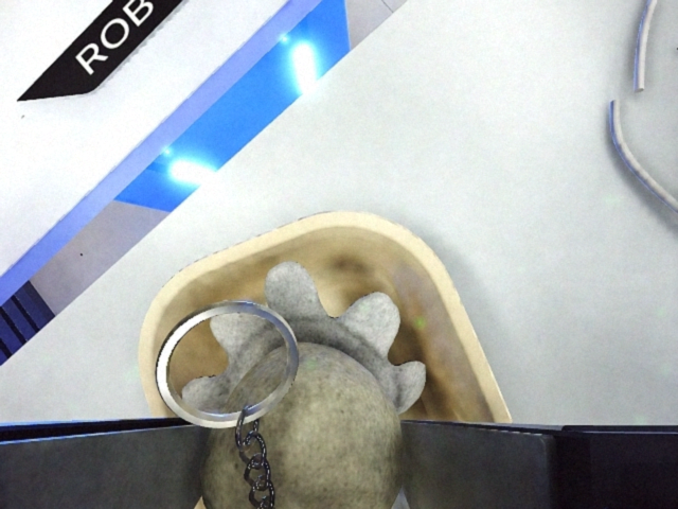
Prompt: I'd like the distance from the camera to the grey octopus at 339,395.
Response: About 8.1 cm.

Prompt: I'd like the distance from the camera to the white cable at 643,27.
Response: About 14.2 cm.

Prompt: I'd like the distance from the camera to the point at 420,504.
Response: About 7.7 cm.

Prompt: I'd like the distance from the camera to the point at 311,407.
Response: About 7.7 cm.

